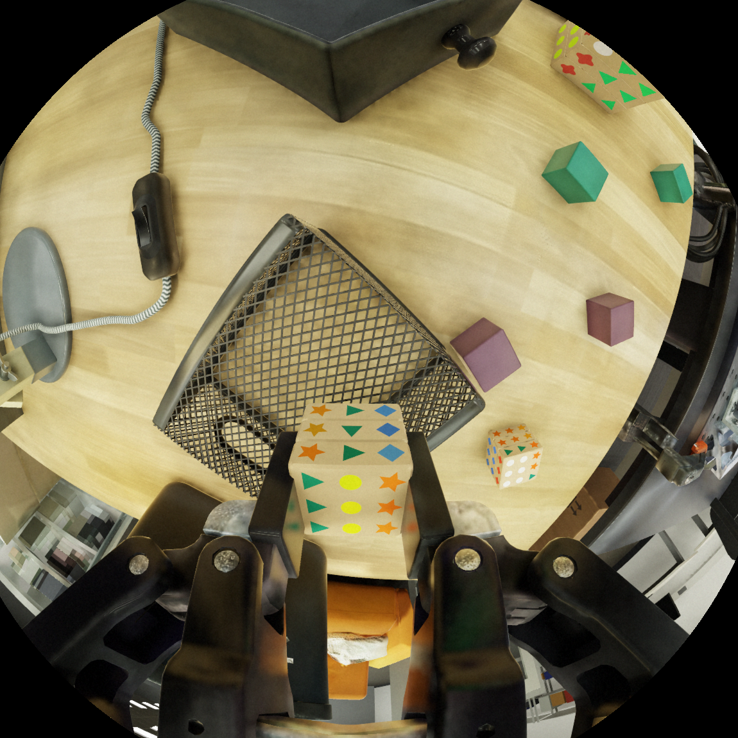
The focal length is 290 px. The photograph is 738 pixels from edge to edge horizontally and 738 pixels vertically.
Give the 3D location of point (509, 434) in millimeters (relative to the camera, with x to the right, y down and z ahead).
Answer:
(96, 44, 177)

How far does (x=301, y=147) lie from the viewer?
0.375ft

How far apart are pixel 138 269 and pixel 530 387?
0.267 meters

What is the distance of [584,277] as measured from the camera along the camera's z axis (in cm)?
14.4

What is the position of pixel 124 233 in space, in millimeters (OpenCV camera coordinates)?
(-153, -88, 121)

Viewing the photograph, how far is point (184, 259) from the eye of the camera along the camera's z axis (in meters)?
0.134

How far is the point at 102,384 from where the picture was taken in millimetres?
162

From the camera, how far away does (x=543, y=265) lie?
142 mm

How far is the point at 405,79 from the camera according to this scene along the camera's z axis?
0.309 ft

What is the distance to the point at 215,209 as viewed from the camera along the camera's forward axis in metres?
0.124

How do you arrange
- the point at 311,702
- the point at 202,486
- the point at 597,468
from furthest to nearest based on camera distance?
the point at 597,468
the point at 202,486
the point at 311,702

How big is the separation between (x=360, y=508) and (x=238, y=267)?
5.28 inches

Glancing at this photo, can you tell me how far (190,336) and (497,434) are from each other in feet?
0.687

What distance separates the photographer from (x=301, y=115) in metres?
0.106

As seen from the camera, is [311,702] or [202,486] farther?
[202,486]

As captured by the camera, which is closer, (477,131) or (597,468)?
(477,131)

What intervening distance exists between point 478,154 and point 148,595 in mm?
203

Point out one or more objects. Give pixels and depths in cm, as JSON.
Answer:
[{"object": "black lamp cable switch", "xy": [147, 226], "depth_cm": 10.7}, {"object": "crumpled cloth", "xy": [352, 650], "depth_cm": 110.1}, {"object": "purple cube", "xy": [492, 355], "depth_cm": 13.6}, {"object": "dark mesh basket", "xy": [264, 254], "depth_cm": 8.1}]
